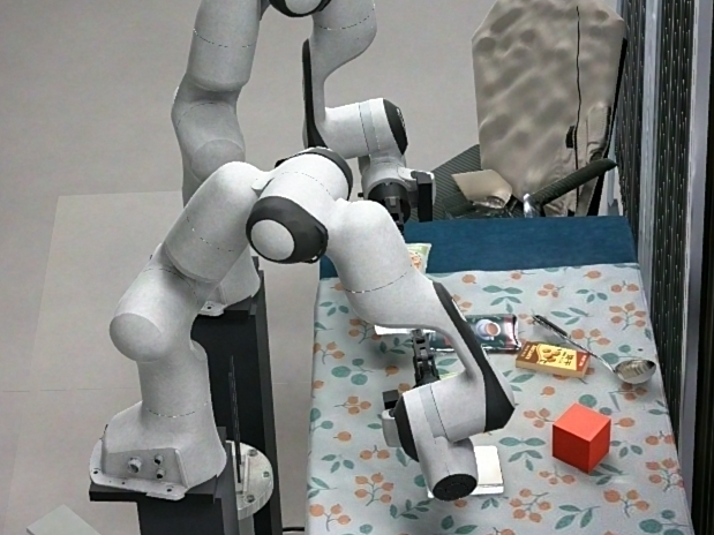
How far does the beige chair cover at 545,112 lie from the point of view of this shot, in cm? Round it. 448 centimetres
Between the silver ladle at 631,371 and the spot at 493,137, what's the distance, in cm? Round it. 115 centimetres
Distance of the spot at 599,30 from the lens, in cm? Round it. 428 centimetres
Let me know the depth of the spot at 493,137. [cm] Round it. 466 centimetres
